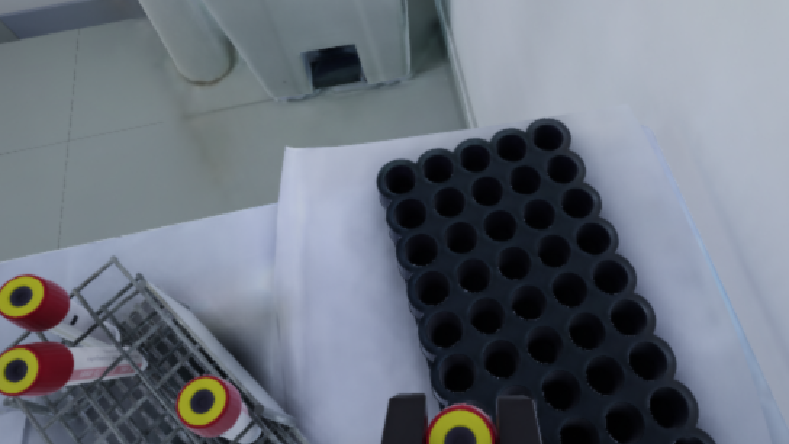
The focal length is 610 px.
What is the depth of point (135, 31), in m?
1.399
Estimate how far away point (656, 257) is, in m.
0.283
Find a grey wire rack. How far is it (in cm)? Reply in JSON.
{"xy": [179, 315], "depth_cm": 23.4}
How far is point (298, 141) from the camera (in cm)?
124.4
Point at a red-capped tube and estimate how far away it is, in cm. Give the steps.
Position in the image: (36, 360)
Edges: (30, 344), (36, 395)
Apparent size = sqrt((36 - 30)**2 + (395 - 344)**2) = 51 px
True size ~ 1.6 cm
Distance = focal length * true size / apparent size = 610 * 1.6 / 51 = 19.1 cm
